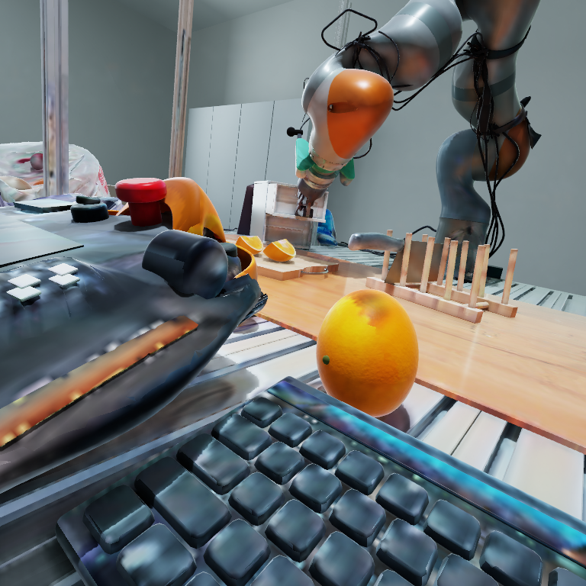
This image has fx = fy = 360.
A string stretched from the whole orange at pixel x=374, y=339 to pixel x=478, y=73 would measure 84.3 centimeters.
Of the two, the knife at pixel x=393, y=277 and pixel x=465, y=184, the one nearest the camera is the knife at pixel x=393, y=277.
The camera's distance to the cut orange at pixel x=272, y=251 comes out to 68.2 centimeters.
Depth comparison of the whole orange at pixel x=374, y=339 and the wooden dish rack at pixel x=481, y=303: the farther is the wooden dish rack.
Comparing pixel x=91, y=226 with pixel x=362, y=239, the nearer to the camera is pixel x=91, y=226.
From the camera's viewpoint, the closer of pixel x=170, y=318 and pixel x=67, y=433 is pixel x=67, y=433.
From the camera's viewpoint, the closer of pixel x=178, y=188 and pixel x=478, y=73 is pixel x=178, y=188.
A straight line from the cut orange at pixel x=272, y=251 to the wooden dish rack at pixel x=481, y=303 would be 37.8 centimeters long.
